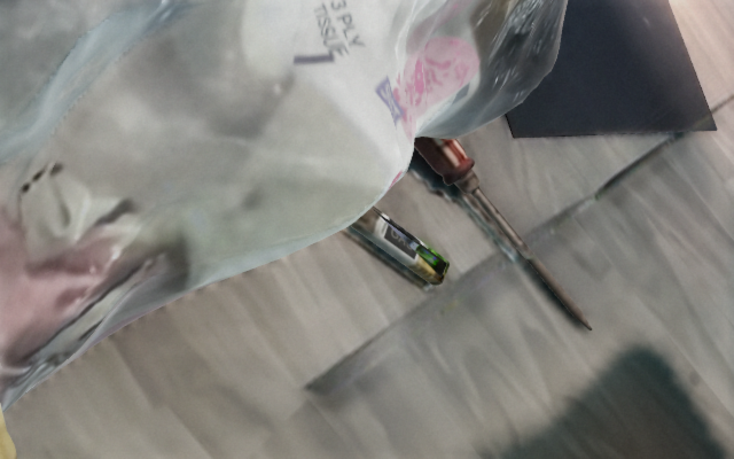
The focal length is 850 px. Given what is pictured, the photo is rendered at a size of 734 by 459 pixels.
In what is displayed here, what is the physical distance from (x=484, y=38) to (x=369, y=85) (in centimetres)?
15.4

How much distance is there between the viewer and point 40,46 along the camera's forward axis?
0.235m

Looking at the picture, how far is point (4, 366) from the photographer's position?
0.943 feet

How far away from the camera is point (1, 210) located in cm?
27.0

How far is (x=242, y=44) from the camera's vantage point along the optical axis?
0.943 ft

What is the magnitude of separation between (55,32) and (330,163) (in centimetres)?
10.4

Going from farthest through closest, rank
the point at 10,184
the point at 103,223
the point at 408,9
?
1. the point at 408,9
2. the point at 103,223
3. the point at 10,184

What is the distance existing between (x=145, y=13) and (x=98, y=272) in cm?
9.7

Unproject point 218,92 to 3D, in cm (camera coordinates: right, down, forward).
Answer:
(-5.1, -4.7, 28.9)

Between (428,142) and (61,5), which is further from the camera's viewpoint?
(428,142)

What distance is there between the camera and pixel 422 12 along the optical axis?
375mm

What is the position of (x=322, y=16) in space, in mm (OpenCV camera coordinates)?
(-16, -77, 308)

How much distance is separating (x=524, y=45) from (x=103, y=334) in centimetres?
29.3

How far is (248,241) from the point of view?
12.45 inches

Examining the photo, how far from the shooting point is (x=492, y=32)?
458 millimetres

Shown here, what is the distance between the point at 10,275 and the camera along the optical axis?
0.916 ft

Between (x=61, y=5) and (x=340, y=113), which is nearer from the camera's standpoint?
(x=61, y=5)
